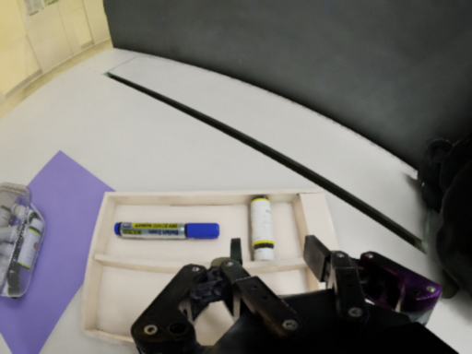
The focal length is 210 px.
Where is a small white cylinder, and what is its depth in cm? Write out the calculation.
Pixel: (260, 218)
Edge pixels: (251, 223), (271, 222)
Apparent size = sqrt((271 - 251)^2 + (223 - 222)^2) = 20 px
Actual size ≈ 2.3 cm
Depth = focal length * actual size / apparent size = 210 * 2.3 / 20 = 24.1 cm
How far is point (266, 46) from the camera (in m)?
0.381
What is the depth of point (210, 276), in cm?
10.8
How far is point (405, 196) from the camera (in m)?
0.286
